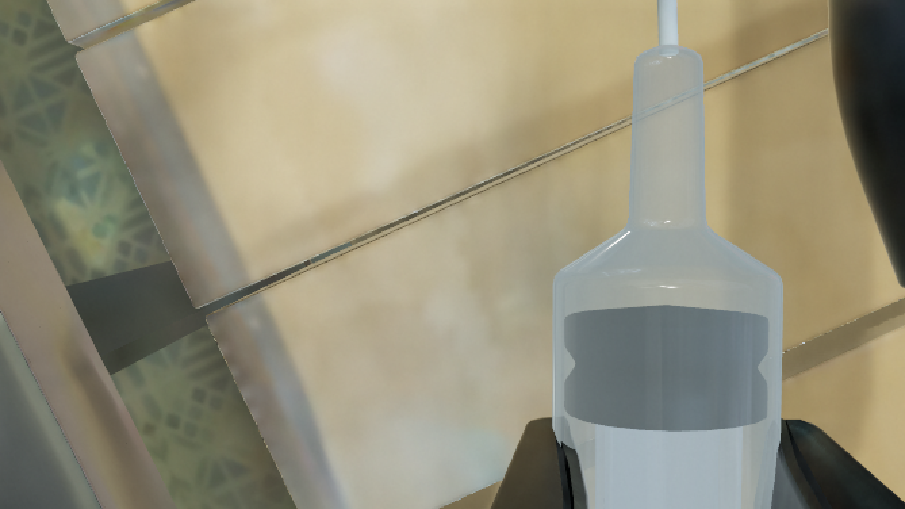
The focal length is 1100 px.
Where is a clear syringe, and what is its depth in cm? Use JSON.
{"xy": [679, 356], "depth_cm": 8.2}
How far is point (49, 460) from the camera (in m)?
0.155
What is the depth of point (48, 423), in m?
0.154
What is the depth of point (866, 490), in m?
0.081
